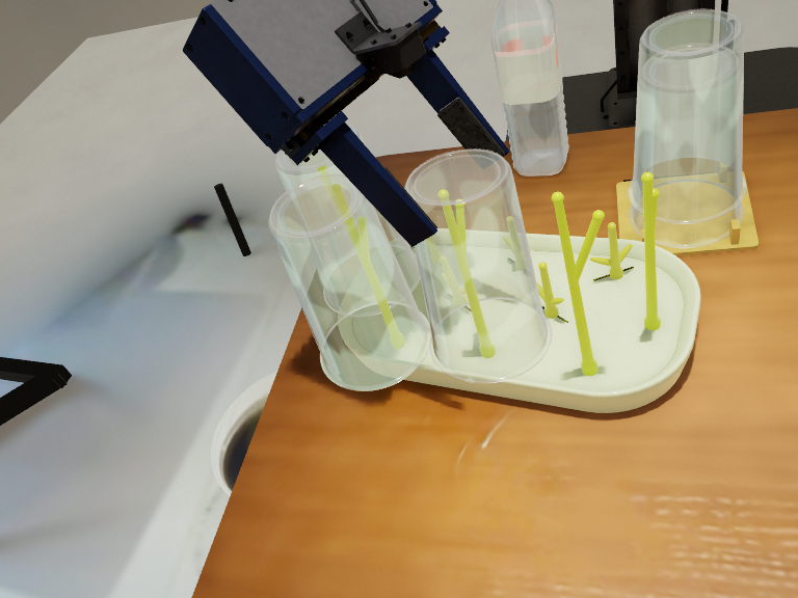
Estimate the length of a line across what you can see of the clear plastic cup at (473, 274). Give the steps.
Real size ≈ 17.1 cm
Opposite edges: (443, 152), (501, 382)
Size in pixels = √((501 − 443)² + (382 − 152)²) = 237 px
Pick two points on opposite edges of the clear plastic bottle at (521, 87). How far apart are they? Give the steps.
Real size ≈ 6.0 cm
Opposite edges: (499, 90), (561, 84)
Size in pixels = √((561 − 499)² + (90 − 84)²) = 62 px
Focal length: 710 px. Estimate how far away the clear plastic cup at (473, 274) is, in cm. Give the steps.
Distance from the camera = focal length × real size / size in pixels = 710 × 17.1 / 237 = 51.2 cm
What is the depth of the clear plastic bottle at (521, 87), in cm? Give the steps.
Distance from the camera = focal length × real size / size in pixels = 710 × 6.0 / 62 = 68.7 cm
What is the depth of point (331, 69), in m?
0.42
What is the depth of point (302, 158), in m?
0.43
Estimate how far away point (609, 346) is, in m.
0.55
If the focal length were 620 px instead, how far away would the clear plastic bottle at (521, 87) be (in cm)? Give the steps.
Distance from the camera = focal length × real size / size in pixels = 620 × 6.0 / 62 = 60.0 cm
